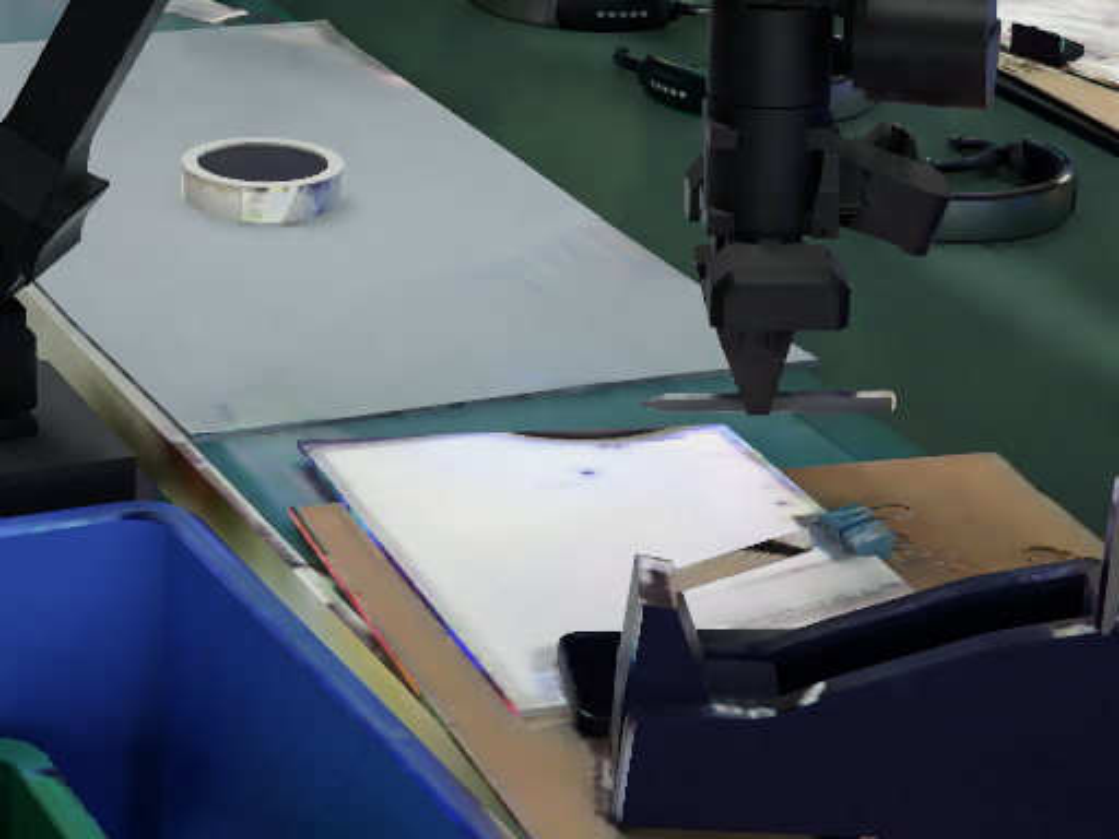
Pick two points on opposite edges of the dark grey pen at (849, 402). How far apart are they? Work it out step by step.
Physical size ≈ 5.8 cm
Edge pixels: (773, 402), (895, 402)
Size in pixels = 895 - 773 = 122 px
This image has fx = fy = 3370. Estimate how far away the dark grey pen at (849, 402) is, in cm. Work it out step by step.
Distance from the camera = focal length × physical size / size in pixels = 3370 × 5.8 / 122 = 160.2 cm
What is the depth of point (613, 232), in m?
2.014
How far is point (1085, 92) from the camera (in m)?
2.335
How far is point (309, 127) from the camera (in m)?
2.179
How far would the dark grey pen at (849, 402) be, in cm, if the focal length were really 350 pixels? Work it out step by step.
Distance from the camera = focal length × physical size / size in pixels = 350 × 5.8 / 122 = 16.6 cm
